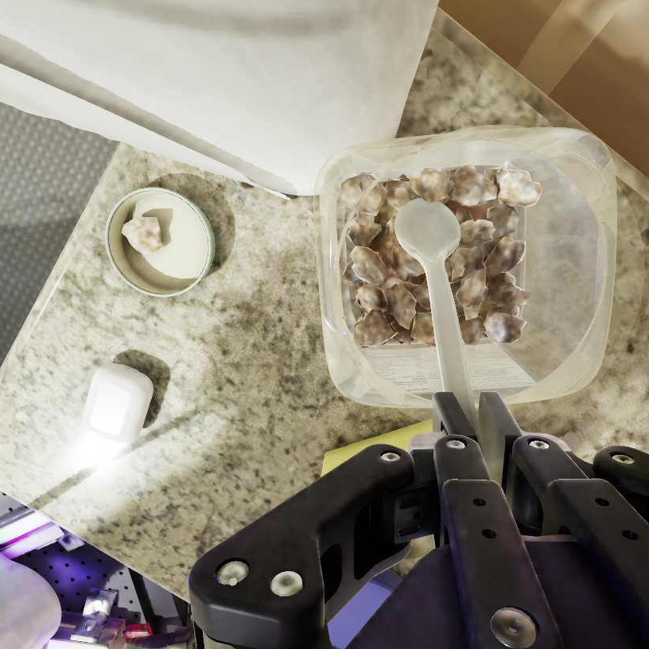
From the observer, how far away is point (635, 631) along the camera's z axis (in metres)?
0.063

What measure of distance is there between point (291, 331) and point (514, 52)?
296mm

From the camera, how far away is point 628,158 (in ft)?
1.223

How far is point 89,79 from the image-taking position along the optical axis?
8.2cm

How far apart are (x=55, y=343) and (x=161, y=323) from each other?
88 mm

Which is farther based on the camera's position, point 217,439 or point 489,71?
point 217,439

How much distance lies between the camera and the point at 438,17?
287 millimetres

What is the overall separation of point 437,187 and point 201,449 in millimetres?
271

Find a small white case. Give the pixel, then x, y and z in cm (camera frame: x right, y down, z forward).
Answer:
(123, 389), at (-14.6, 4.8, 34.1)

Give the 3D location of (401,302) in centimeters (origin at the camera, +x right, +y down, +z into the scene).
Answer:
(4.7, -1.3, 26.6)

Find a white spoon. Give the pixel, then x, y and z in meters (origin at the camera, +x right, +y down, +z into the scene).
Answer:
[437,223], at (0.067, -0.058, 0.258)

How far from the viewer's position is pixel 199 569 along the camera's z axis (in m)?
0.078

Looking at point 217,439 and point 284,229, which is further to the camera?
point 217,439

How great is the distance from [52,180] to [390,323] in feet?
4.512

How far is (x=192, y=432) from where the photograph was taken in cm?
36.8

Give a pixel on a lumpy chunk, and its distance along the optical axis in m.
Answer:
(479, 184), 0.248 m

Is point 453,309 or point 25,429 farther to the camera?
point 25,429

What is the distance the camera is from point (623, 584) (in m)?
0.065

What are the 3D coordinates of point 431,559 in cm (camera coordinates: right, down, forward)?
(2.0, 4.3, 8.0)

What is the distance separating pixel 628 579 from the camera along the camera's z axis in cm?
6.5
